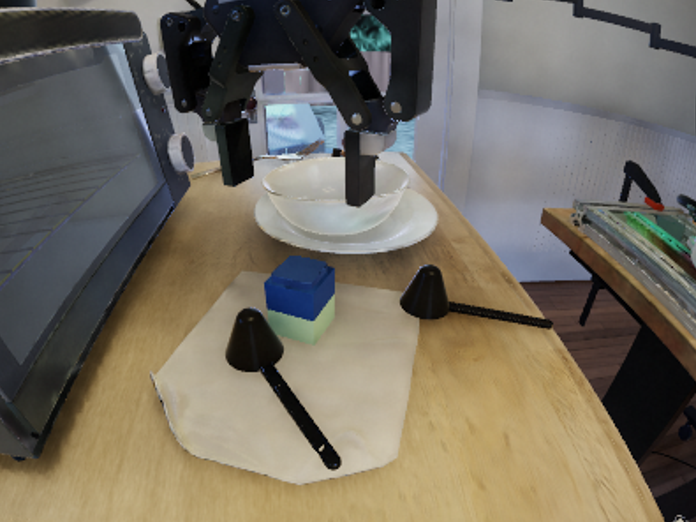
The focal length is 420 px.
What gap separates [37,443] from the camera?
14.7 cm

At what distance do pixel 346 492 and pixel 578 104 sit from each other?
195.6 centimetres

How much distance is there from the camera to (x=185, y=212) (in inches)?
17.20

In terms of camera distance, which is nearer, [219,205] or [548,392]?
[548,392]

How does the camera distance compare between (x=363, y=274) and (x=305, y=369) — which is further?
(x=363, y=274)

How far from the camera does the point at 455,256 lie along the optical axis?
359 mm

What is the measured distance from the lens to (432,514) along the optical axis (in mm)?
159

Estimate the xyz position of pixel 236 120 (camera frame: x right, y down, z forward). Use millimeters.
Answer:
(-59, -79, 219)

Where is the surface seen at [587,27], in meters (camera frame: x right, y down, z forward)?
(1.057, -1.042, 1.445)

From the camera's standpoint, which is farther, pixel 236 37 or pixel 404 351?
pixel 404 351

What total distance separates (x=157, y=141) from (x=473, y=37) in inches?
58.14

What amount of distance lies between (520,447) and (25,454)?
246 mm

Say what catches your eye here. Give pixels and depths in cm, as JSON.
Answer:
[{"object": "white napkin", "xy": [351, 408], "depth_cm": 20.9}, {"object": "blue toy block", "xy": [307, 277], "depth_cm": 23.8}]

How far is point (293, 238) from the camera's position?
33.8cm

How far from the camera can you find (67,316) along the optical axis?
190 mm

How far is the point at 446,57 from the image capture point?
58.72 inches

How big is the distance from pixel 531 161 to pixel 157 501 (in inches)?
75.48

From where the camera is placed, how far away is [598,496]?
6.34 inches
